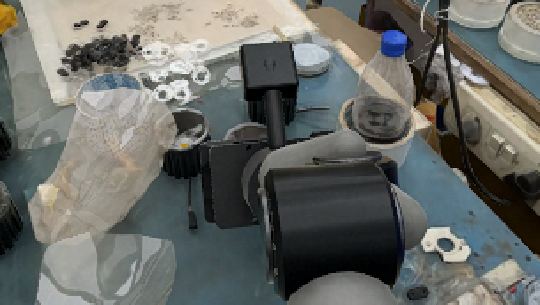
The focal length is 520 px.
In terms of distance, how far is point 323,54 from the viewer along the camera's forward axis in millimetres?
713

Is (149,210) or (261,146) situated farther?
(149,210)

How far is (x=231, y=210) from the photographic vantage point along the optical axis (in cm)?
40.6

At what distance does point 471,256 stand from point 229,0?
0.51m

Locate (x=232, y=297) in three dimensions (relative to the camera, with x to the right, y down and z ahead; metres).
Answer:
(-0.036, 0.134, 0.494)

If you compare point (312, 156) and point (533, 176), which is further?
point (533, 176)

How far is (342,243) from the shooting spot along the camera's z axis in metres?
0.23

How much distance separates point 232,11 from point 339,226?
611 mm

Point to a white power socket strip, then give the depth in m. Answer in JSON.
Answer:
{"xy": [512, 160], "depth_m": 0.734}

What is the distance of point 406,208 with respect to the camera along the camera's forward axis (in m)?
0.25

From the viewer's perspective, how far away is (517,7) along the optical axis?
30.32 inches

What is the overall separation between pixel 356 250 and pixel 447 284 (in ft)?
1.06

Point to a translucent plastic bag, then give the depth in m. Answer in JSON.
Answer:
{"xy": [119, 169], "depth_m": 0.481}

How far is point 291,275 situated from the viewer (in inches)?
9.10

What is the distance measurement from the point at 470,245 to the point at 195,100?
361 millimetres

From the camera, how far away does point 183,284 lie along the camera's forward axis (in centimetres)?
49.9

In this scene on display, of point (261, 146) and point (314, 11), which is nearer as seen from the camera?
point (261, 146)

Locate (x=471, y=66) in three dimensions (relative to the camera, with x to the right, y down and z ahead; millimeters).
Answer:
(302, -131, 782)

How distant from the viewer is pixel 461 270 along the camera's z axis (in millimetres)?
526
